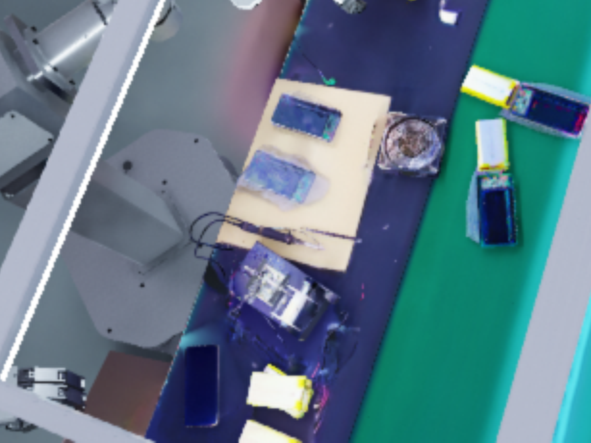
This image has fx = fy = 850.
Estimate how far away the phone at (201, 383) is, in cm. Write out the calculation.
Physical span ≈ 16.6 cm
Opposite edges: (201, 345), (201, 427)
Span in the image = 427 − 345 = 82 px
Distance from the camera = focal length × physical span / span in the image = 850 × 16.6 / 82 = 172.1 cm
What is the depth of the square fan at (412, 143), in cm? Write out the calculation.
Physical span ≈ 13.0 cm
Opposite edges: (407, 175), (417, 115)
Span in the image = √((417 − 407)² + (175 − 115)²) = 61 px
Distance from the camera = focal length × physical span / span in the image = 850 × 13.0 / 61 = 181.1 cm
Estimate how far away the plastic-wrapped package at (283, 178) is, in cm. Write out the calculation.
Physical span ≈ 18.5 cm
Opposite edges: (249, 163), (323, 197)
Span in the image = √((323 − 249)² + (197 − 163)²) = 81 px
Distance from the camera = focal length × physical span / span in the image = 850 × 18.5 / 81 = 194.1 cm
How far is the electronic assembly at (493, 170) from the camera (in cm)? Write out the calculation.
Physical span ≈ 27.0 cm
Opposite edges: (490, 119), (498, 246)
Span in the image = √((498 − 490)² + (246 − 119)²) = 127 px
Distance from the camera = focal length × physical span / span in the image = 850 × 27.0 / 127 = 180.7 cm
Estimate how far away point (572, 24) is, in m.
1.86
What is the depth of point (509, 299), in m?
1.70
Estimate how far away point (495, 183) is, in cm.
177.4
